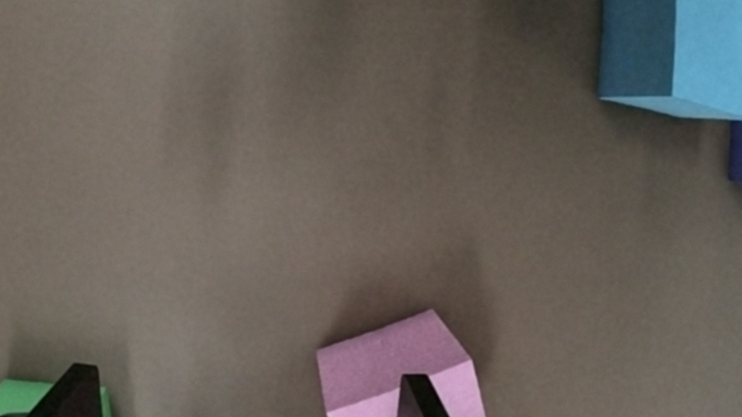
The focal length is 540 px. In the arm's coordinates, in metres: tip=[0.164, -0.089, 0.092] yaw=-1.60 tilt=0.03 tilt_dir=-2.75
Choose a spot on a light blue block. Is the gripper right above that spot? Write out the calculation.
Light blue block: at (660, 40)
Spot straight below the gripper: (262, 295)
Gap right in the image ~ 0.165 m
Gap up in the image ~ 0.126 m
Image right, in the arm's axes = (cos(yaw), sin(yaw)) = (cos(-1.60), sin(-1.60)) = (-0.029, -1.000)
Image up, in the arm's axes = (-sin(yaw), cos(yaw)) = (1.000, -0.029)
Move = gap right * image right + gap up * image up = 0.165 * (-0.029, -1.000) + 0.126 * (1.000, -0.029) = (0.121, -0.169) m
New position = tip + move = (0.164, -0.089) + (0.121, -0.169) = (0.285, -0.258) m
Length of the move = sqrt(0.121**2 + (-0.169)**2) = 0.208 m
Lined up (within 0.02 m)? 0.208 >= 0.02, so no
